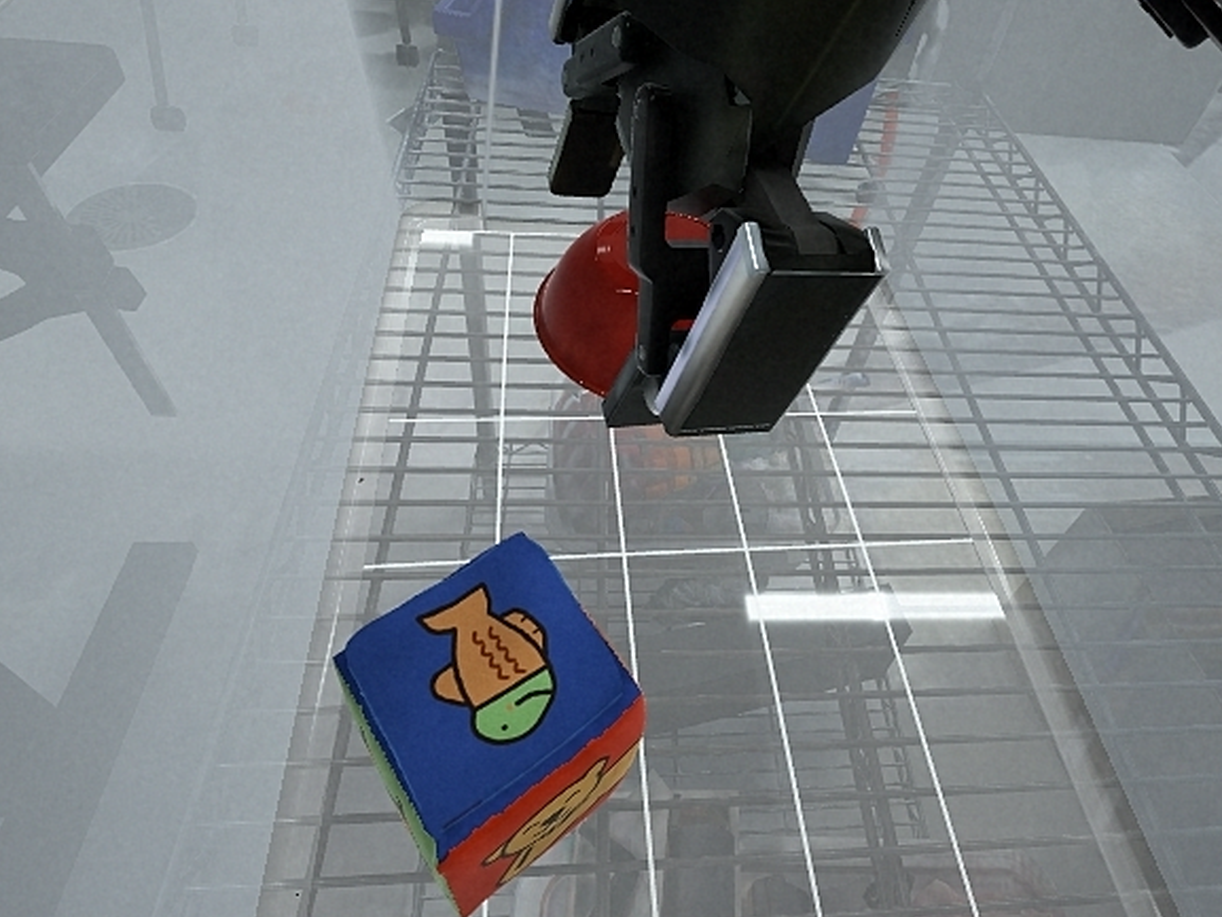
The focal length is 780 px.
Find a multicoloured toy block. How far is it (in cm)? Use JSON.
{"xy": [534, 695], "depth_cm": 23.9}
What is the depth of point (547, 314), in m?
0.464
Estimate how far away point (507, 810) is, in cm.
22.6
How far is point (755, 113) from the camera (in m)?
0.155
